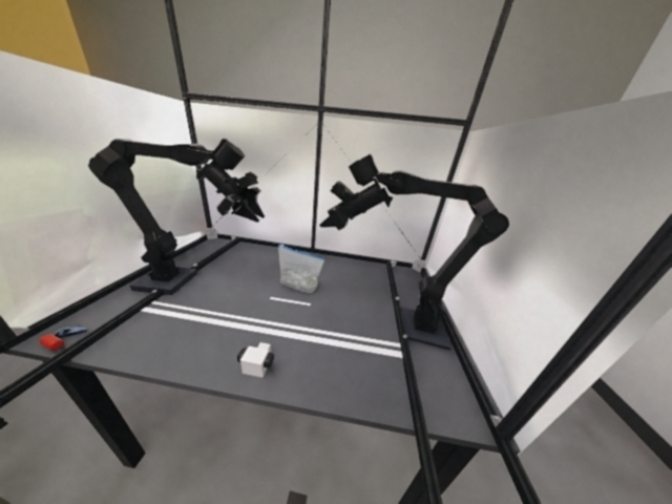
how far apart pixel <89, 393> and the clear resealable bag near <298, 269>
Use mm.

748

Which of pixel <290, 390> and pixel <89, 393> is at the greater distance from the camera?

pixel <89, 393>

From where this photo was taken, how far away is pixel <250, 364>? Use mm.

490

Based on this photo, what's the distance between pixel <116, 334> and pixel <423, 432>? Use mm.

804

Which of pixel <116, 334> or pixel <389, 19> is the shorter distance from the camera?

pixel <116, 334>

